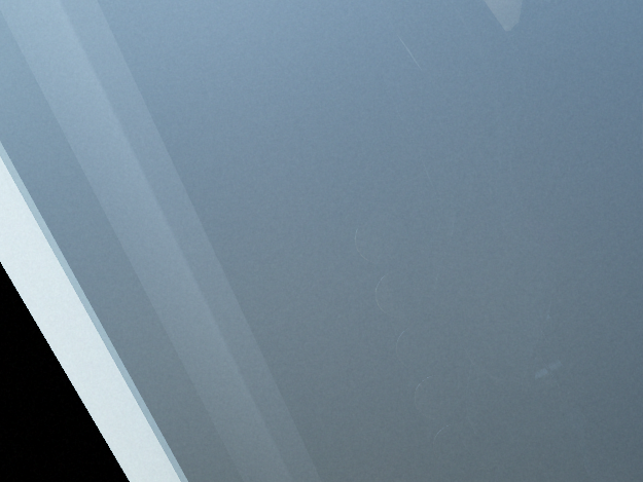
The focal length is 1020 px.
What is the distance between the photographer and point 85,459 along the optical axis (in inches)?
40.01

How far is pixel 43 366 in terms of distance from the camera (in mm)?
955

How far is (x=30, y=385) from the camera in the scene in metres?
0.979

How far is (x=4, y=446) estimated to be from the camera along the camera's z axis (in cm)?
105.4

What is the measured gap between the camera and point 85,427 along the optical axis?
3.232 ft

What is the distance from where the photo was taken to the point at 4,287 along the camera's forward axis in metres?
0.910

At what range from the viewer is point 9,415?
40.14 inches

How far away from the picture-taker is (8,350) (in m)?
0.960

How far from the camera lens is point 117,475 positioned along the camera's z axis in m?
1.012
